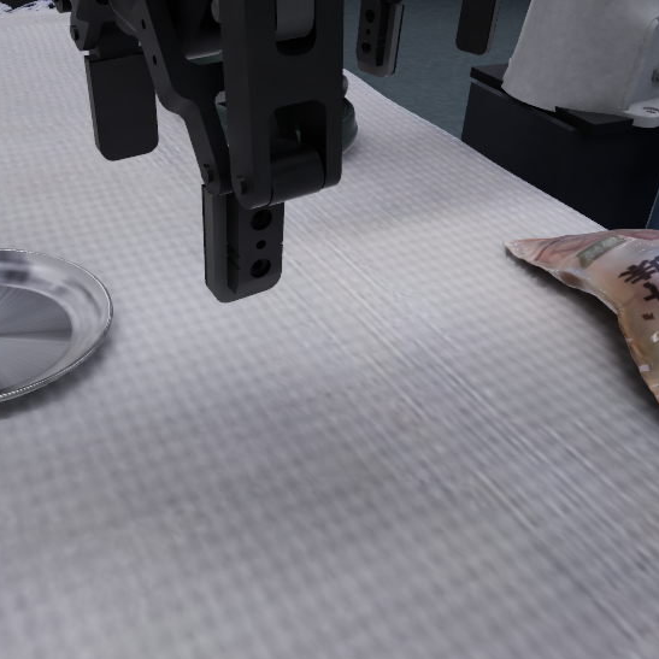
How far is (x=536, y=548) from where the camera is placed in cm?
31.6

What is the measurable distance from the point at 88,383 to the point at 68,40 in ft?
1.90

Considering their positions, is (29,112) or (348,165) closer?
(348,165)

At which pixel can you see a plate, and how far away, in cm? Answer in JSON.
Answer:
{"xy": [56, 312], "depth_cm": 42.0}

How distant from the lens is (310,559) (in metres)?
0.30

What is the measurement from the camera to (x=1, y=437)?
0.34 meters

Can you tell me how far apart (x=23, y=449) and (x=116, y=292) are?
129 millimetres

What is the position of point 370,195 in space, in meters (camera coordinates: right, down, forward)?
(0.028, -0.092, 0.574)

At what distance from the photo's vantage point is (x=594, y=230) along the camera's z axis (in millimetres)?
555

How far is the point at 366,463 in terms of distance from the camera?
13.66 inches

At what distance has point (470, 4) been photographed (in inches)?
19.88

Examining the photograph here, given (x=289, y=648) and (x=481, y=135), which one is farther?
(x=481, y=135)

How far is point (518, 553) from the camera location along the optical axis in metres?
0.31

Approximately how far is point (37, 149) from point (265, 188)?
45.9 centimetres

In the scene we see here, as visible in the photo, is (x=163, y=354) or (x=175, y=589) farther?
(x=163, y=354)

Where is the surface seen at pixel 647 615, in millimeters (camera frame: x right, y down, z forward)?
(112, 101, 294)

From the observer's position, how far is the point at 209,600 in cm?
28.2

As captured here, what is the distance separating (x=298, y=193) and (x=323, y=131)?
0.051 feet
